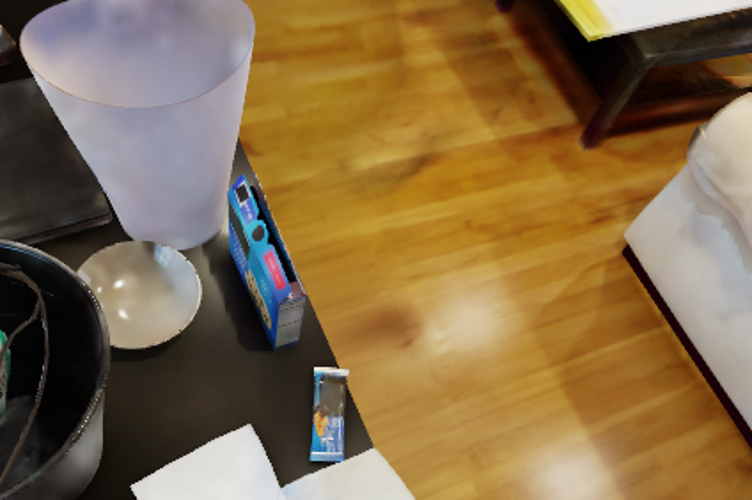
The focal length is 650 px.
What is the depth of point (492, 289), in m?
1.995
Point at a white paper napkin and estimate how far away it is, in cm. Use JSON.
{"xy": [219, 479], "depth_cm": 84.4}
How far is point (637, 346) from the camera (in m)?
2.004
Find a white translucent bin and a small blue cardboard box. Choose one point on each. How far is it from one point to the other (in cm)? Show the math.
White translucent bin: pixel (128, 117), depth ≈ 70.2 cm
Small blue cardboard box: pixel (254, 236), depth ≈ 84.6 cm
Offset across the image ≈ 15.1 cm
Depth offset = 84.6 - 70.2 = 14.4 cm
Straight-line distance = √(offset across the image² + depth offset²) = √(15.1² + 14.4²) = 20.9 cm
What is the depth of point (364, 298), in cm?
189.4
